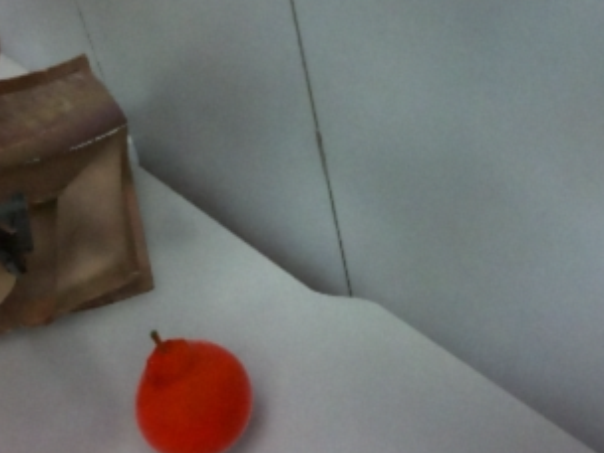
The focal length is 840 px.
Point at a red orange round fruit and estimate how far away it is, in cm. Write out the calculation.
Position in the image: (181, 394)
Edge pixels: (137, 388), (250, 414)
Apparent size = sqrt((250 - 137)^2 + (414 - 388)^2) = 116 px
Actual size: about 8.3 cm
Distance = focal length * actual size / apparent size = 840 * 8.3 / 116 = 60.1 cm
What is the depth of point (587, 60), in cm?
39.1
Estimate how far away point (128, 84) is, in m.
0.91
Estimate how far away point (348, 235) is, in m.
0.68
